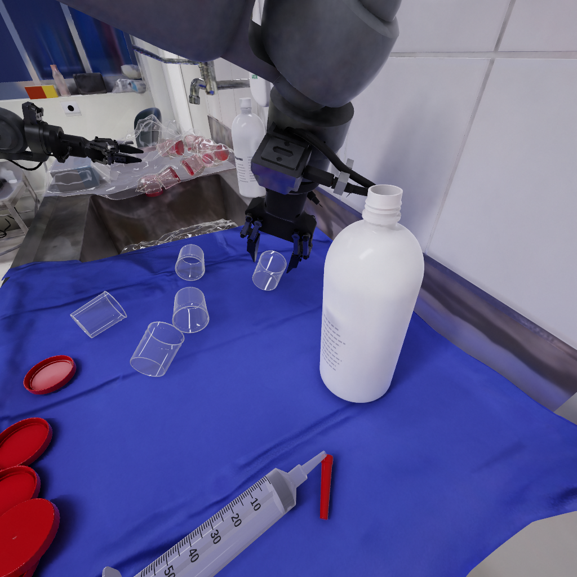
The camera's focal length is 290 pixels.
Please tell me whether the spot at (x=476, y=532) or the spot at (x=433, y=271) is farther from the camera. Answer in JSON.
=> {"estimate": "spot at (x=433, y=271)"}
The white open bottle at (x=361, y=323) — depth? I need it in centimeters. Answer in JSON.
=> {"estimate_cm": 24.7}
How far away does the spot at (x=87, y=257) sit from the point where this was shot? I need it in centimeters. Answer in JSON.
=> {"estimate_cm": 63.8}
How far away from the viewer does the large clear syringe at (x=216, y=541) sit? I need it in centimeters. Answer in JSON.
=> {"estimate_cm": 20.3}
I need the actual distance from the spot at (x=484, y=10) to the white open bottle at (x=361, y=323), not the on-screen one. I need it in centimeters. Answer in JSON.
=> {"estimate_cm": 29.2}
